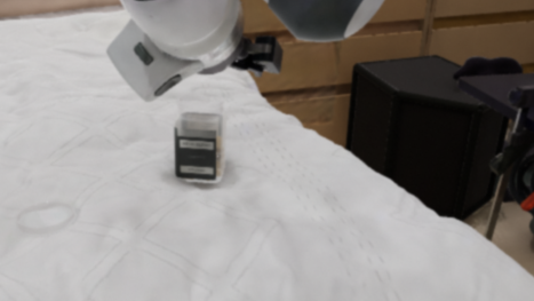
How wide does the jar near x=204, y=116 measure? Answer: 7.4 centimeters
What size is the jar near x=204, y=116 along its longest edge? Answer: 12.6 centimeters
